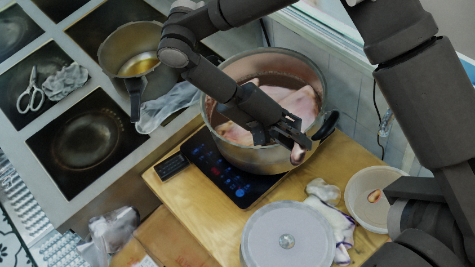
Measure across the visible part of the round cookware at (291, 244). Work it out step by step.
True size ≈ 22.3 cm
Edge pixels: (240, 244), (335, 244)
Size in pixels = 335 - 240 = 95 px
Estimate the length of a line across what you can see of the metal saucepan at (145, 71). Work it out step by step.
True size ≈ 26.3 cm
Edge pixels: (120, 25), (160, 96)
Size in pixels = √((160 - 120)² + (96 - 25)²) = 81 px
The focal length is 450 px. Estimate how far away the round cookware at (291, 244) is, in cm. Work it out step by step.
Distance = focal length · true size / size in pixels = 450 · 22.3 / 95 = 105.6 cm
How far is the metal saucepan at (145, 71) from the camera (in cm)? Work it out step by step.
Distance = focal length · true size / size in pixels = 450 · 26.3 / 81 = 146.1 cm
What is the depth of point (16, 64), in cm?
167.2
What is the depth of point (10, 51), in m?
1.720
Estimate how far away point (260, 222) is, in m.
1.128
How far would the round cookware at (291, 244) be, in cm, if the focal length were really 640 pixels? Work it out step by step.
Distance = focal length · true size / size in pixels = 640 · 22.3 / 95 = 150.2 cm
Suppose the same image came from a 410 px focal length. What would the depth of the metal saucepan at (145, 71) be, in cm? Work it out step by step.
Distance = focal length · true size / size in pixels = 410 · 26.3 / 81 = 133.1 cm
